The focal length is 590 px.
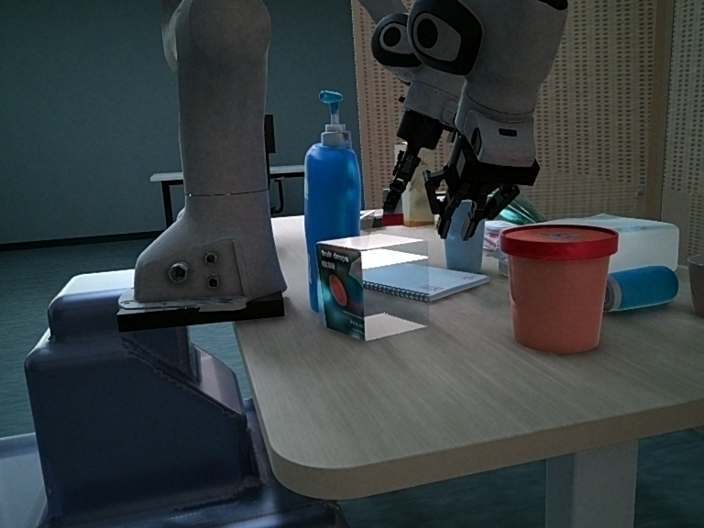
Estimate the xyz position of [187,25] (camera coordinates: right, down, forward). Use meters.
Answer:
(-0.180, -0.262, 0.647)

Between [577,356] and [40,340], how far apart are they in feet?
2.714

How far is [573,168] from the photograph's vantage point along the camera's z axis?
201.0 cm

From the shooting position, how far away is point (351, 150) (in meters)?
0.773

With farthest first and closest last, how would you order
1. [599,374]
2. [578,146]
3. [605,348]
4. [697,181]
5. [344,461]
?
[578,146] → [697,181] → [605,348] → [599,374] → [344,461]

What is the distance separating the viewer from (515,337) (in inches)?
24.72

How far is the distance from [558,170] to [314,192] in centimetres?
152.0

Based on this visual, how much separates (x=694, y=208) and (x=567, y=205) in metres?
0.391

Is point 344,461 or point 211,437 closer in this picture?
point 344,461

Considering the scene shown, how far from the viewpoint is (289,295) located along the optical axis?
2.839 feet

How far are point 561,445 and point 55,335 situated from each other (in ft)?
2.574

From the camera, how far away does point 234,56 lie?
0.658 meters

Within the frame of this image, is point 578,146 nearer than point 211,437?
No

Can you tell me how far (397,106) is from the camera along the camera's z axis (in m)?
2.091

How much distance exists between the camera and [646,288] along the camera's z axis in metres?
0.702

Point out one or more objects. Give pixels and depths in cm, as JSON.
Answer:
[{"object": "orange tub", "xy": [554, 313], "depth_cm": 58.1}, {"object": "blue cylinder", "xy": [656, 284], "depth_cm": 70.6}, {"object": "white notepad", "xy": [459, 282], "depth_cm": 85.1}]

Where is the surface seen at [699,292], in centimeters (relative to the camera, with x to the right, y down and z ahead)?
(39.9, 3.3, 67.8)

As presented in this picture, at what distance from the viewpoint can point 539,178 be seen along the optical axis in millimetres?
2067
